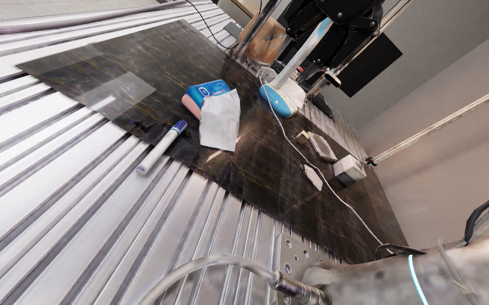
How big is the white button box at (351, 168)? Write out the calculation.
True size ≈ 9.8 cm
Edge pixels: (336, 177), (362, 163)
Size in the image = √((362 - 336)² + (177 - 163)²) = 30 px
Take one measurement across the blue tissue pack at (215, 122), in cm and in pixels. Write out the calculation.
True size ≈ 16.5 cm
Edge pixels: (206, 82), (222, 149)
Size in the image = √((222 - 206)² + (149 - 82)²) = 69 px
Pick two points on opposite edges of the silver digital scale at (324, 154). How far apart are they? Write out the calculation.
True size ≈ 12.9 cm
Edge pixels: (313, 133), (330, 161)
Size in the image = √((330 - 313)² + (161 - 133)²) = 33 px
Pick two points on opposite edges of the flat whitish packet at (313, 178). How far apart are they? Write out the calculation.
True size ≈ 8.5 cm
Edge pixels: (303, 165), (321, 188)
Size in the image = √((321 - 303)² + (188 - 165)²) = 29 px
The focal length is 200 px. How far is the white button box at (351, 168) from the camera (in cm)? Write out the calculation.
Depth = focal length · true size / size in the image = 200 · 9.8 / 30 = 65.3 cm
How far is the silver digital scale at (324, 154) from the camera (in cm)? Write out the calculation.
Depth = focal length · true size / size in the image = 200 · 12.9 / 33 = 78.2 cm
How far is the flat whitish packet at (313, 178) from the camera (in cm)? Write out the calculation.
Depth = focal length · true size / size in the image = 200 · 8.5 / 29 = 58.6 cm
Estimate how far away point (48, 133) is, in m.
0.268
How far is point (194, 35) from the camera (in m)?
0.724
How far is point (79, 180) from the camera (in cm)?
26.8
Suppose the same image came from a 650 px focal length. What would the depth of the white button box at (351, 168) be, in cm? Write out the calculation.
Depth = focal length · true size / size in the image = 650 · 9.8 / 30 = 212.3 cm
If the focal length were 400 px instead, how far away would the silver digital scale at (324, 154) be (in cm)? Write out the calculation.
Depth = focal length · true size / size in the image = 400 · 12.9 / 33 = 156.4 cm
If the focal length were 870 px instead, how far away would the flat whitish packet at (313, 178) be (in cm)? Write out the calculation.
Depth = focal length · true size / size in the image = 870 · 8.5 / 29 = 255.0 cm
